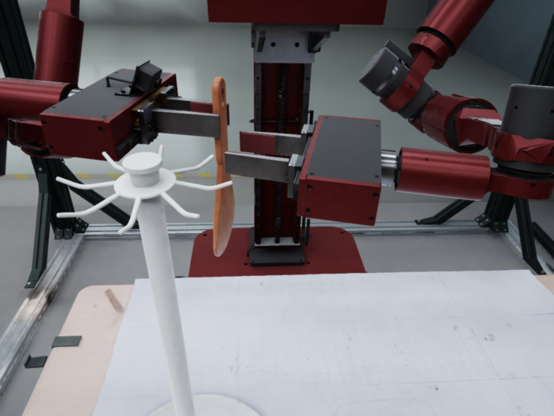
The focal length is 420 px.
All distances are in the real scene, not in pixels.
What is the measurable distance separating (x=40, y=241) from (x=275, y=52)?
1313 mm

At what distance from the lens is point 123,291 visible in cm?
80.3

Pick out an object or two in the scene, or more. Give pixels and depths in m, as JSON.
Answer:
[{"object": "white hook stand", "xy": [144, 191], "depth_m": 0.273}, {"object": "brown wooden spatula", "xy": [223, 220], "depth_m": 0.510}]

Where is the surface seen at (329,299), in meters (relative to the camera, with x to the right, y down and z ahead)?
(0.096, 0.167, 0.772)

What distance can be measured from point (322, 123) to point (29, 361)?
63.1 cm

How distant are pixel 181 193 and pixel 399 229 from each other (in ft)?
3.834

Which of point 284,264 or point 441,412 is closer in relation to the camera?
point 441,412

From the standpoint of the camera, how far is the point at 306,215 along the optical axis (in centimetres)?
40.3

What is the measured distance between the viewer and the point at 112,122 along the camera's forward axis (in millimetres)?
398

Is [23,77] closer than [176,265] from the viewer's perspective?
Yes

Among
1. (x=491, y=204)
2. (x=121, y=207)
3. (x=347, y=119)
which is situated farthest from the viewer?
(x=121, y=207)

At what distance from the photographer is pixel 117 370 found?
2.097 ft

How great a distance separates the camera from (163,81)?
0.495 metres

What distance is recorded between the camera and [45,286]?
1.642m

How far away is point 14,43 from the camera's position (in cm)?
147.7

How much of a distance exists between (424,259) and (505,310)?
3.852 ft

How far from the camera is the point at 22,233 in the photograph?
1.988 m

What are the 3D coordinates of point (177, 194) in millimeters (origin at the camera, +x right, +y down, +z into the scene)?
(-547, -76, 2327)
